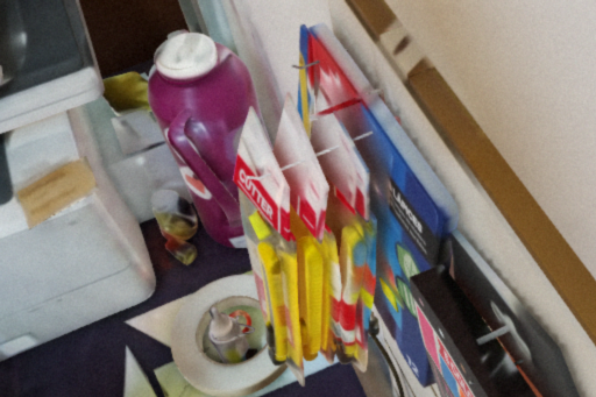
Prompt: Can you tell how far the chalk marker pack seen at (499,381) is from the camera? (Unit: centimetres)
Response: 26.7 cm

Prompt: How long do you think the small tan rectangle seen at (61,185) is? (Unit: centimetres)
Response: 7.2 cm

